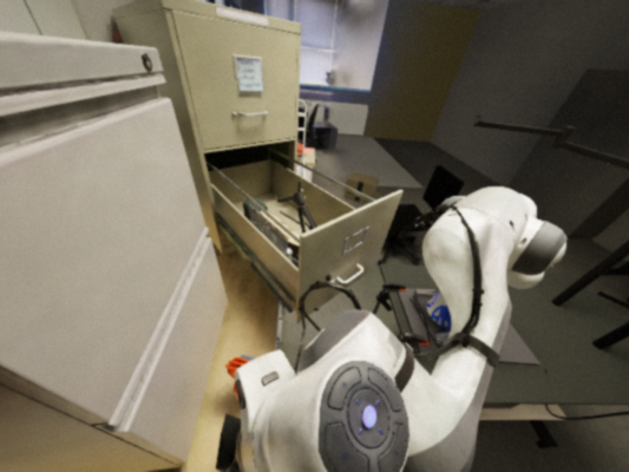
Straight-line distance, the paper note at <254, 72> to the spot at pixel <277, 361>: 29.9 inches.
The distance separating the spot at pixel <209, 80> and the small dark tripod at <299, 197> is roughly 15.5 inches.
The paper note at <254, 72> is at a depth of 25.9 inches.
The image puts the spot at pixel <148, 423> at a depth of 12.4 inches.
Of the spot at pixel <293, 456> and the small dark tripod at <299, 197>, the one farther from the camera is the small dark tripod at <299, 197>.
